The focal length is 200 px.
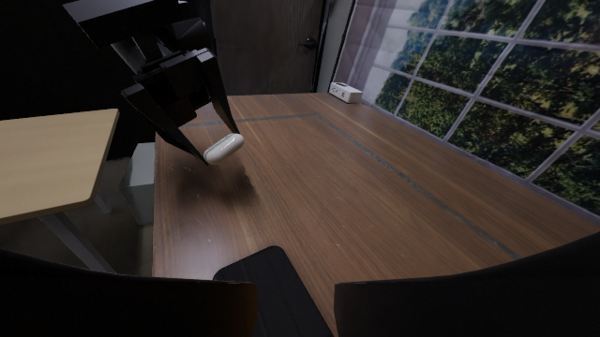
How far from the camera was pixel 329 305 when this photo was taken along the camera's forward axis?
8.88 inches

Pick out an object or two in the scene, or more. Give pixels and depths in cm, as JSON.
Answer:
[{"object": "white box", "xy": [347, 94], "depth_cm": 80.8}, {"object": "white earbud case", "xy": [216, 153], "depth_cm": 26.8}]

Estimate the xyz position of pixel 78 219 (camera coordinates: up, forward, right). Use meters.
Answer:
(-0.309, 1.210, -1.339)

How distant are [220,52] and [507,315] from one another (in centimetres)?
200.9

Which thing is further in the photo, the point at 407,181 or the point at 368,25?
the point at 368,25

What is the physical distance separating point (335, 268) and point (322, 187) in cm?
15.6

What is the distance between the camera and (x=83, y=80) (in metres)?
1.32

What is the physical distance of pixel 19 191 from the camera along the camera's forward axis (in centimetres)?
59.2

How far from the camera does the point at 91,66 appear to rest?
1.30 m

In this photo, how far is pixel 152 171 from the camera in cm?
116.7

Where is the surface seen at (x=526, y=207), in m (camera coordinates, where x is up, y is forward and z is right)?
(-0.080, 0.412, 0.466)

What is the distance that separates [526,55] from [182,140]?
0.72 metres

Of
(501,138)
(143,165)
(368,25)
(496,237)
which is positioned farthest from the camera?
(143,165)

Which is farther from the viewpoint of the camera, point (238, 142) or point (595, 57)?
point (595, 57)

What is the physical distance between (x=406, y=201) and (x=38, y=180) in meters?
1.06

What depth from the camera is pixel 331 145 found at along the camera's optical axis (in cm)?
52.4

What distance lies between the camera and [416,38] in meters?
0.66

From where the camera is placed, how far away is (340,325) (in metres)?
0.06
